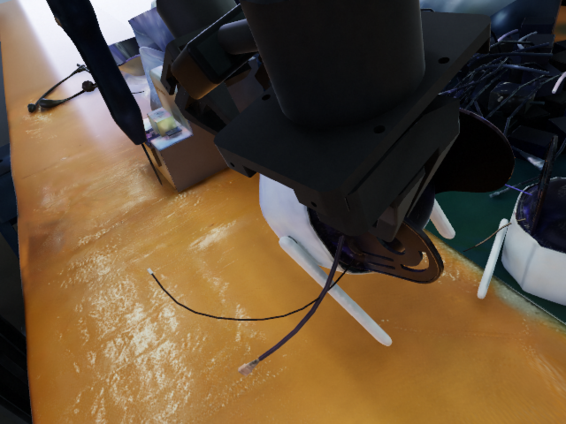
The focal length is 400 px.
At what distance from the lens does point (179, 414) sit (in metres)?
0.367

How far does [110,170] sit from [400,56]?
2.300 ft

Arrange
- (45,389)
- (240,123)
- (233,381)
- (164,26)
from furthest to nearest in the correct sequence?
(164,26), (45,389), (233,381), (240,123)

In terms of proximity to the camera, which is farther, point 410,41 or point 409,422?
point 409,422

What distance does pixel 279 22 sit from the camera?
4.55 inches

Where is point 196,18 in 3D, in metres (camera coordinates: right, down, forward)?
(-0.064, -0.143, 0.296)

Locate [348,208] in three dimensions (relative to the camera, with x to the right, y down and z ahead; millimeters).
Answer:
(22, -1, 132)

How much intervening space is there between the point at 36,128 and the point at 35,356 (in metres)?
0.685

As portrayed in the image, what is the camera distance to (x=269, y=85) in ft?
1.168

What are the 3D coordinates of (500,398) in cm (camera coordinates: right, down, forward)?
(17.9, 15.3, 32.7)

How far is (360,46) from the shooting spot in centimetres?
11.7

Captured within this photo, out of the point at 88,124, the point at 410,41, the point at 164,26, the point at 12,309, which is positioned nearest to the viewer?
the point at 410,41

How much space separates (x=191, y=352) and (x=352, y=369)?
16.6cm

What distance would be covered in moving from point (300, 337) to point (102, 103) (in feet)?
2.751

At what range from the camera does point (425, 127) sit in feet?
0.493

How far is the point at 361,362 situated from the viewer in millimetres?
372

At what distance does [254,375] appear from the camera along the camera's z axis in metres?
0.382

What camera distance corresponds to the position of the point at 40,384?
419 mm

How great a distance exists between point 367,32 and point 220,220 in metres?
0.468

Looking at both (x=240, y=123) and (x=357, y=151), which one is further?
(x=240, y=123)

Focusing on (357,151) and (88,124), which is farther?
(88,124)

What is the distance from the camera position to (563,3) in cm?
91.7

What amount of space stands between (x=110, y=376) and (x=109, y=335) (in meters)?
0.054
